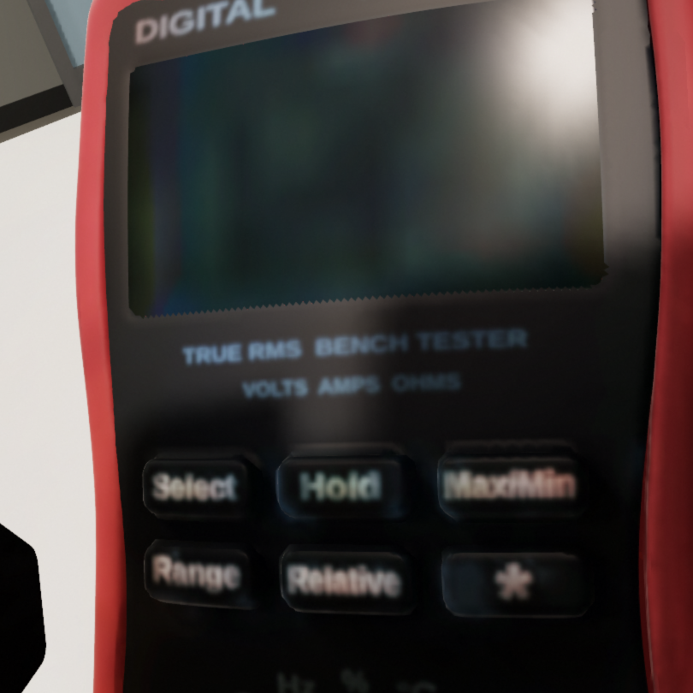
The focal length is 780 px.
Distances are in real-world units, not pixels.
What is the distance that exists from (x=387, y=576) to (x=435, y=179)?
0.043m

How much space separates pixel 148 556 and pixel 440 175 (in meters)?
0.054

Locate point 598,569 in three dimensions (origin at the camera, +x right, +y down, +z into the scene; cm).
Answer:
(2.5, 2.2, 7.7)

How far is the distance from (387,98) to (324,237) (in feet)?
0.056

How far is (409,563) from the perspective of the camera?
0.263 ft

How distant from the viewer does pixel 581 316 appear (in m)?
0.079

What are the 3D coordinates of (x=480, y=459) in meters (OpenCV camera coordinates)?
(0.014, 0.011, 0.079)

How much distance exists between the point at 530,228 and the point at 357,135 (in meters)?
0.023

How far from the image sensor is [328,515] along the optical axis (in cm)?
8.3

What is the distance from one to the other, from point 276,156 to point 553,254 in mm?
34

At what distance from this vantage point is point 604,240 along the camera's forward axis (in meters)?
0.079

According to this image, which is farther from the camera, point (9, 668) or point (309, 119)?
point (309, 119)

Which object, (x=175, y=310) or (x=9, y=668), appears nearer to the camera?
(x=9, y=668)

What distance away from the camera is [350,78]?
90 mm

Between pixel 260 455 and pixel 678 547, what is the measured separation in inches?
1.75

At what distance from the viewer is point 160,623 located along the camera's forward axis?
0.300 ft

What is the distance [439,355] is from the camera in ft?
0.271

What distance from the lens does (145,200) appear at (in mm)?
97

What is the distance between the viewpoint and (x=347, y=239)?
0.288 ft

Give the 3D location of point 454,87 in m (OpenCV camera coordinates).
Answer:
(0.012, -0.029, 0.086)
